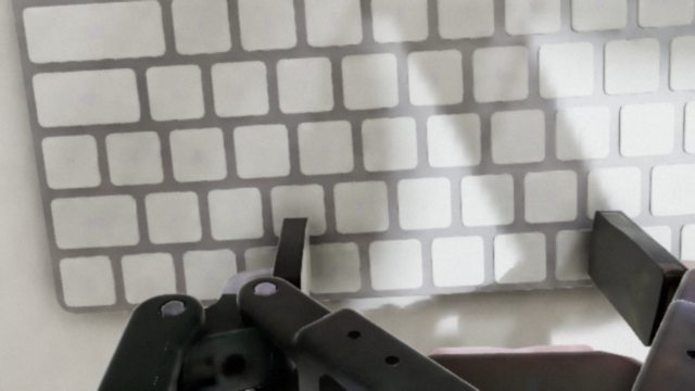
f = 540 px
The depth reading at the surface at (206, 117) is 6.3 inches.
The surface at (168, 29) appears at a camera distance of 6.1 inches.
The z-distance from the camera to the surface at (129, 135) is 6.3 inches.
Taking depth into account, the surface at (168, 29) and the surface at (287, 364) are 3.9 inches apart.
